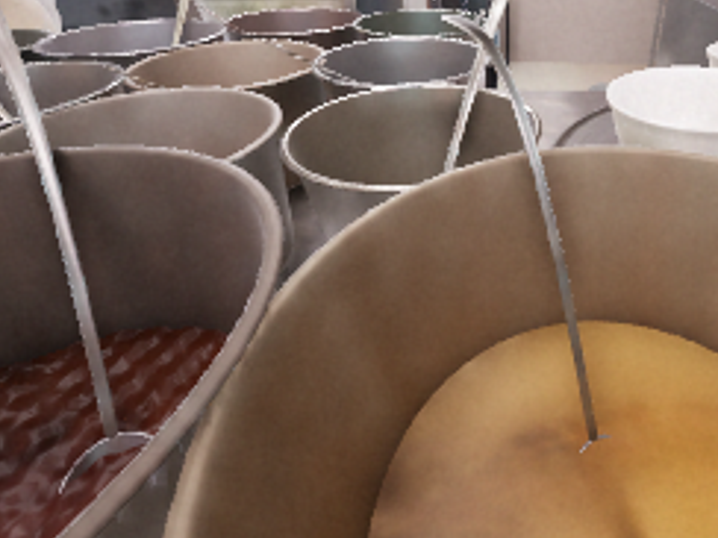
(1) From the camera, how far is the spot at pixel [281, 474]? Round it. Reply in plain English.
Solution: The distance from the camera to the spot at pixel [281, 474] is 12 cm.
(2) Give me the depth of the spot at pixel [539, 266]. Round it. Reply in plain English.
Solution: The spot at pixel [539, 266] is at a depth of 18 cm.
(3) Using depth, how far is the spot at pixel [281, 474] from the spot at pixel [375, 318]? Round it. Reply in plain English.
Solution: Measured in 3D, the distance from the spot at pixel [281, 474] to the spot at pixel [375, 318] is 5 cm.
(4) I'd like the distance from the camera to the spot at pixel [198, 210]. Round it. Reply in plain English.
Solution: Looking through the camera, the spot at pixel [198, 210] is about 20 cm away.
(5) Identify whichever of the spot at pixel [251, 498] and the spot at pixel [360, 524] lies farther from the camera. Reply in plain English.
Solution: Of the spot at pixel [251, 498] and the spot at pixel [360, 524], the more remote from the camera is the spot at pixel [360, 524].
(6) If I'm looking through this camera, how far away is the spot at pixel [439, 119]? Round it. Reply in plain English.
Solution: The camera is separated from the spot at pixel [439, 119] by 29 cm.
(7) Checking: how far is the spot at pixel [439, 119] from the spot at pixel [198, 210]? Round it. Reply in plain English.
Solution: From the spot at pixel [439, 119] to the spot at pixel [198, 210] it is 16 cm.
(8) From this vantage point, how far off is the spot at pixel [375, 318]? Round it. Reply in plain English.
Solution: In camera coordinates, the spot at pixel [375, 318] has a depth of 15 cm.
